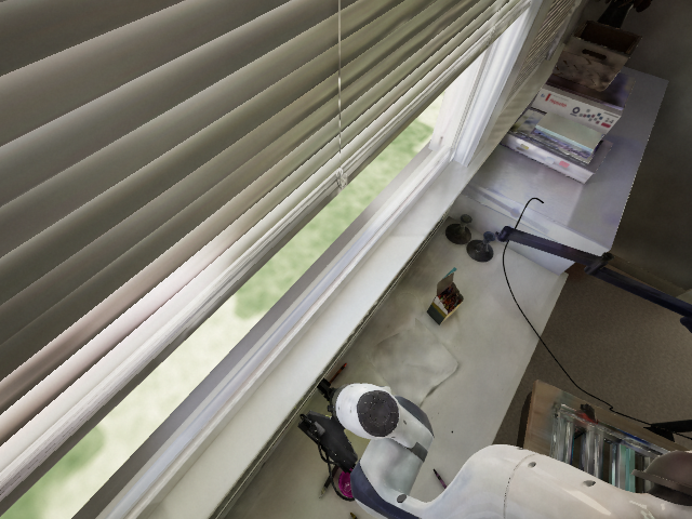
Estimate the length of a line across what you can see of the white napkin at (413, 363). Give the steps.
Real span ≈ 18.1 cm
Opposite edges: (389, 337), (434, 385)
Span in the image = √((434 - 389)² + (385 - 337)²) = 66 px
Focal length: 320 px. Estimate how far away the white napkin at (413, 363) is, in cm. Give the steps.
Distance from the camera = focal length × real span / span in the image = 320 × 18.1 / 66 = 87.8 cm
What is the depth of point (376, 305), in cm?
99.7
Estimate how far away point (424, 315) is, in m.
1.017
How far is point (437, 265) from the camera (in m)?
1.112
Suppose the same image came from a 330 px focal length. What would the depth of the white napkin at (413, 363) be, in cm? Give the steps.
Distance from the camera = focal length × real span / span in the image = 330 × 18.1 / 66 = 90.5 cm
